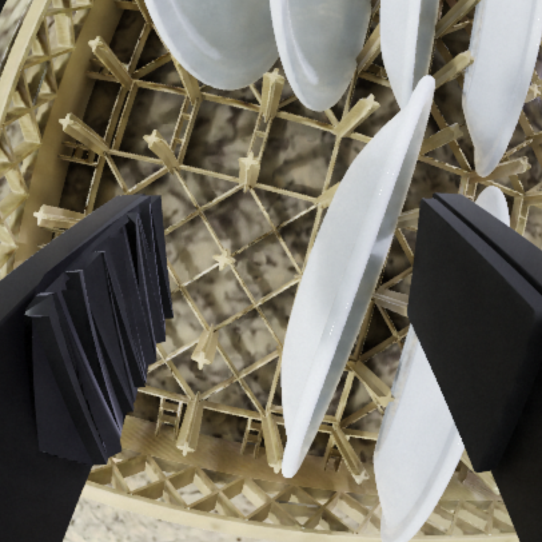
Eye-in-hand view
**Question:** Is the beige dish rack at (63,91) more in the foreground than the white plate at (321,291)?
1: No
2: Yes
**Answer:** 1

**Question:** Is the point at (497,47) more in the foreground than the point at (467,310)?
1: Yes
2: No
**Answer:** 2

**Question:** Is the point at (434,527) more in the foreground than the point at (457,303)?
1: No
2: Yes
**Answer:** 1

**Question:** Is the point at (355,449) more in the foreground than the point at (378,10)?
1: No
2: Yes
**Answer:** 1

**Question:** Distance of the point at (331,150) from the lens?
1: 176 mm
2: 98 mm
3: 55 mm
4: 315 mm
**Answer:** 4

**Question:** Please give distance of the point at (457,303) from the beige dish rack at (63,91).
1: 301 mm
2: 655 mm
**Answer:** 1

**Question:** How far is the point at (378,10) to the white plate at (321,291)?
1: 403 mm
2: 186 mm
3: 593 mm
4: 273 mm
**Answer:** 4

